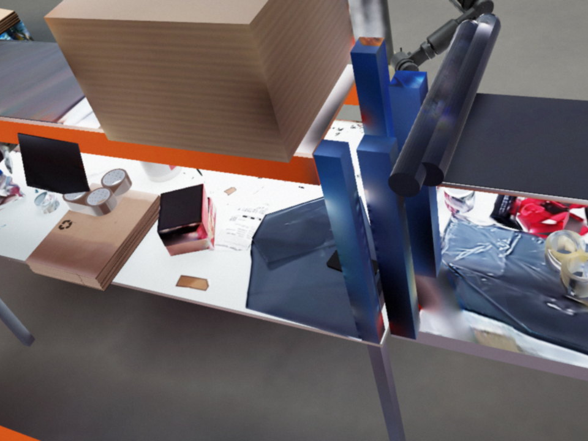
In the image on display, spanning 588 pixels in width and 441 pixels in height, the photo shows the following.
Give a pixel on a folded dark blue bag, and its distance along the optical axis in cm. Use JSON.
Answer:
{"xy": [297, 229], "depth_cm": 215.8}

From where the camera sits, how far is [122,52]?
1.305 meters

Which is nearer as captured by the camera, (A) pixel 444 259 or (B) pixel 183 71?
(B) pixel 183 71

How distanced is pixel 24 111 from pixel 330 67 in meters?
0.811

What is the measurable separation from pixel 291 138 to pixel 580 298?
95.7 cm

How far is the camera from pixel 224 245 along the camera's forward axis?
7.211 ft

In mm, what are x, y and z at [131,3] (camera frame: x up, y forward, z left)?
(418, 1280, 314)

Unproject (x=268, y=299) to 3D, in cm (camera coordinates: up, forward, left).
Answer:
(-23.7, 198.8, 7.6)

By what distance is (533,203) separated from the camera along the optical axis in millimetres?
1982

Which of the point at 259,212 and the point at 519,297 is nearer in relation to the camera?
the point at 519,297

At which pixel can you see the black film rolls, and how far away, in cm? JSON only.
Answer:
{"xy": [457, 84], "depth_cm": 141.5}

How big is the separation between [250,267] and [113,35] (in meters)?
0.982

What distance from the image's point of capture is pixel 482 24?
1559 mm

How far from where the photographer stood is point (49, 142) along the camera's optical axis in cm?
170.5

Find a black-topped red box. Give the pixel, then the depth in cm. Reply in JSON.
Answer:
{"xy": [192, 211], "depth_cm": 214.3}

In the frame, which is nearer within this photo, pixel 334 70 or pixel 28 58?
pixel 334 70

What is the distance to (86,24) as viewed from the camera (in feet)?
4.221

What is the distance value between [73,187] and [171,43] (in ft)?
2.426

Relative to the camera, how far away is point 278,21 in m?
1.217

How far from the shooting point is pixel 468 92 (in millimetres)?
1405
